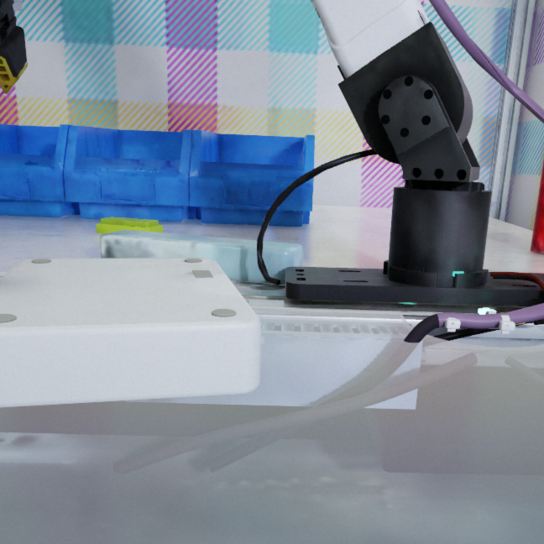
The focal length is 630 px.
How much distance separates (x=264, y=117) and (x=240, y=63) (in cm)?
9.7

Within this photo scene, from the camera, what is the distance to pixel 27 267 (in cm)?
33.6

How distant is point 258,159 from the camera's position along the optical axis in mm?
1016

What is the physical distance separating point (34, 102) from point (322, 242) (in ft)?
2.369

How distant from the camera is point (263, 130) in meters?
1.188

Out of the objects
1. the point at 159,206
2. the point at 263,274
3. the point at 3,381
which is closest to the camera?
the point at 3,381

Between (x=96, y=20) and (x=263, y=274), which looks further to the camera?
(x=96, y=20)

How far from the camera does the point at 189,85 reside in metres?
1.177

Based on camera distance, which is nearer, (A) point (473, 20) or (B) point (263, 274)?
(B) point (263, 274)

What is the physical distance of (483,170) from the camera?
3.923ft

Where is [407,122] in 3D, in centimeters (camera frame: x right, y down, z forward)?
(7.8, -8.4, 37.7)

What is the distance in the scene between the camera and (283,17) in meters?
1.157

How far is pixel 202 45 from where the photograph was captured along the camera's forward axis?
1.166 meters

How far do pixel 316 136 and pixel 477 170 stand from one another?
78.6 cm

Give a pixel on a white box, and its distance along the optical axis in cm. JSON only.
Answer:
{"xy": [51, 315], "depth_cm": 24.4}

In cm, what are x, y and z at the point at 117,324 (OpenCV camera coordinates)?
(-5.6, 2.0, 23.4)

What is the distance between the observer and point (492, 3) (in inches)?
45.26

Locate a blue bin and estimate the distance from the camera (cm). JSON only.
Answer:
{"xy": [34, 172], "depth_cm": 81.0}

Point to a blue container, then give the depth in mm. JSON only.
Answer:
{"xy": [145, 165], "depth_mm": 810}

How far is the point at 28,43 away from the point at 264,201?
620 mm
